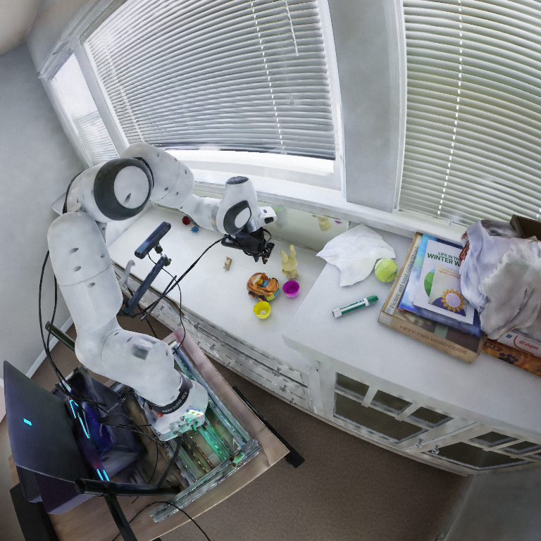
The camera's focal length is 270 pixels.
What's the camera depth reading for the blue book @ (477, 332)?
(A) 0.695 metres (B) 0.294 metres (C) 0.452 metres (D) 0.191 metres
(C)
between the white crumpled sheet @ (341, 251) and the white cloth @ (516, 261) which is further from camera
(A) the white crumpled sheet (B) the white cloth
(A)
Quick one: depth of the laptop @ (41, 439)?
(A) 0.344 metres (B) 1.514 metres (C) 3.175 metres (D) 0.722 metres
(A)
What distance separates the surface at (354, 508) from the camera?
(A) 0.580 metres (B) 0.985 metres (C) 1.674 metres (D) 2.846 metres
(B)
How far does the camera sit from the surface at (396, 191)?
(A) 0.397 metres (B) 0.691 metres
(B)
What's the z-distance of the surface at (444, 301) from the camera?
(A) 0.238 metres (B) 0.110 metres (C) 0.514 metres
(C)
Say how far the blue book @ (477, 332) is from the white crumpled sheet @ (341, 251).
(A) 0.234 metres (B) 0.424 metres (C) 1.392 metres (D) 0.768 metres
(B)
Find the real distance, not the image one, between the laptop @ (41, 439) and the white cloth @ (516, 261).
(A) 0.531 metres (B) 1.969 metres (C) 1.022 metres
(C)
